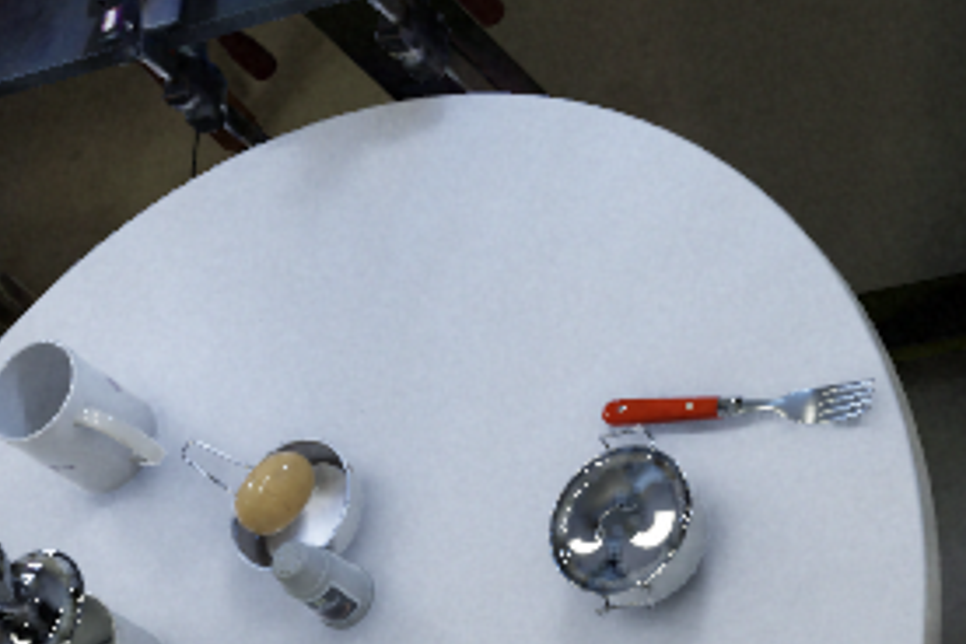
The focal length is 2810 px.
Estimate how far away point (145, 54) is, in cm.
205.8
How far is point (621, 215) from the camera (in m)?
1.917
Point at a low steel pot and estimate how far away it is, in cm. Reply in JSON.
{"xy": [642, 593], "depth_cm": 175.0}
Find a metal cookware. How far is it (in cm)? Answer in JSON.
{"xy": [57, 614], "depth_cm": 183.7}
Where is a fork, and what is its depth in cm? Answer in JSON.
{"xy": [796, 404], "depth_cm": 177.3}
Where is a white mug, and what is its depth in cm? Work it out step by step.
Location: (50, 428)
Opposite edges: (0, 369), (143, 468)
Apparent size = √((143 - 0)² + (468 - 369)²) = 174 px
Physical size ≈ 12.5 cm
Distance from the camera = focal length × physical size / apparent size = 2810 × 12.5 / 174 = 201.9 cm
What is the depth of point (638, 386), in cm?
184.7
